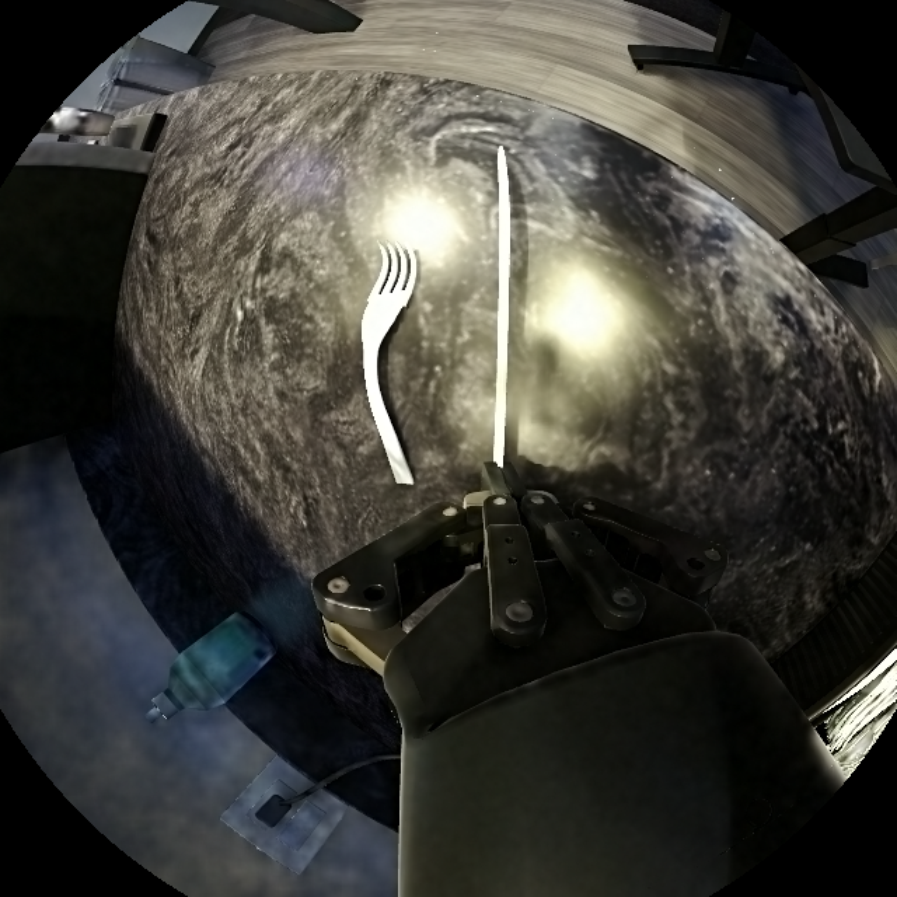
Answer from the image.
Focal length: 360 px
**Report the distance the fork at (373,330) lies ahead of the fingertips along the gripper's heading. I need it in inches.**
The gripper's remaining advance to be level with the fork at (373,330) is 1.8 inches.

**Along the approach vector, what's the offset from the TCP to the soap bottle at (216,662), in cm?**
Along the tool axis, the soap bottle at (216,662) sits beyond the tool tip by 4.8 centimetres.

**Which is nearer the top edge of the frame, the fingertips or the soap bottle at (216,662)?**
The fingertips are nearer the top of the frame than the soap bottle at (216,662).

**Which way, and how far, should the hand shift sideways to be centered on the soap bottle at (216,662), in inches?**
The sideways correction needed to align the end effector with the soap bottle at (216,662) is 11.2 inches left.

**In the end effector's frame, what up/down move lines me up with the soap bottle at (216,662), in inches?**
The up/down offset of the soap bottle at (216,662) from the tool axis, in the gripper frame, is 10.0 inches down.

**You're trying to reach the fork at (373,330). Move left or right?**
To center on the fork at (373,330), the arm must translate left.

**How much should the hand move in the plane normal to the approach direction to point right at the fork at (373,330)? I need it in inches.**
The in-plane displacement from the gripper axis to the fork at (373,330) amounts to 2.5 inches left and 2.8 inches up.

